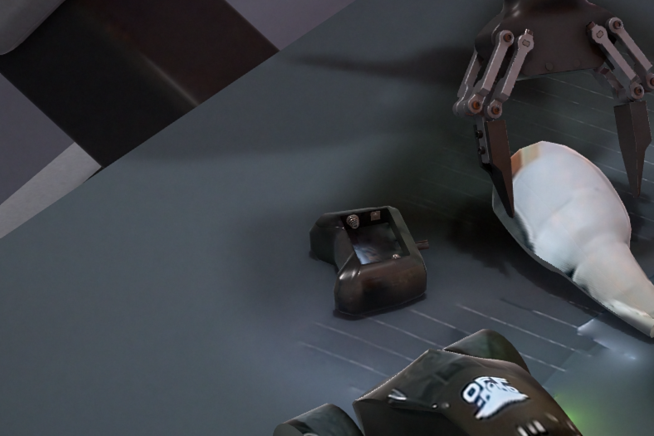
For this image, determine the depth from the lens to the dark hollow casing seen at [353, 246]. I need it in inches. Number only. 47.2
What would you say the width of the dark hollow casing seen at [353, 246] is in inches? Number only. 2.4
